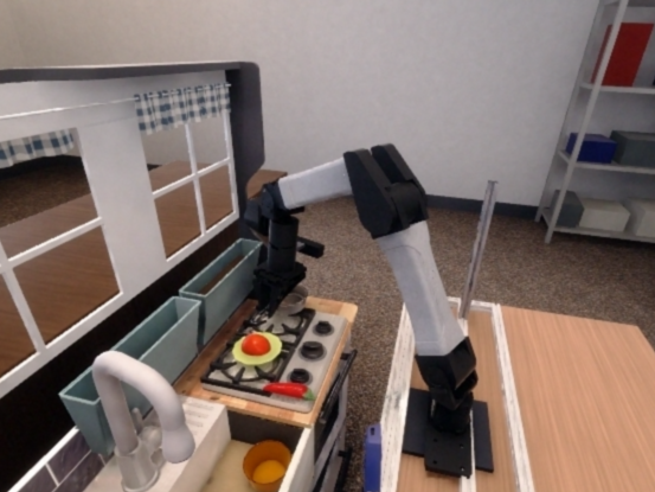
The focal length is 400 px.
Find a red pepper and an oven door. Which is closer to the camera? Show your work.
Red pepper: at (280, 388), depth ≈ 70.8 cm
Oven door: at (333, 464), depth ≈ 103.2 cm
Compare the depths: 70.8 < 103.2
Answer: red pepper
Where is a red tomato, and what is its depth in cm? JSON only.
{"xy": [255, 349], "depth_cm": 76.4}
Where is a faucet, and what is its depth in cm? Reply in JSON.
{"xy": [116, 410], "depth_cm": 50.4}
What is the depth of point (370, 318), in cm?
187.4
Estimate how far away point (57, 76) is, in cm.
42.5
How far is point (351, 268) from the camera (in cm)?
228.9
